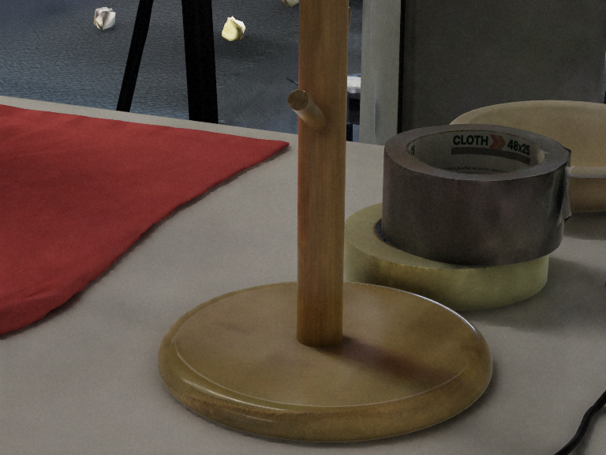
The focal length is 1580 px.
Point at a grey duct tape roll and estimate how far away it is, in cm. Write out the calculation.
Location: (476, 212)
Opposite edges: (382, 191), (568, 197)
Size in pixels = sqrt((568 - 382)^2 + (197 - 191)^2) = 186 px
Physical size: about 10.2 cm
Depth = focal length * physical size / size in pixels = 1580 * 10.2 / 186 = 86.6 cm
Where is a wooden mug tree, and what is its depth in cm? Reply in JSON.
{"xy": [220, 350], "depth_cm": 77.3}
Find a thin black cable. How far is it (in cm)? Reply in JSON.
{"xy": [583, 430], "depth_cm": 71.9}
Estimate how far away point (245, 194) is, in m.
1.03
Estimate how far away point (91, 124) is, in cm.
115.3
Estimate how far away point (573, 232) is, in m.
0.97
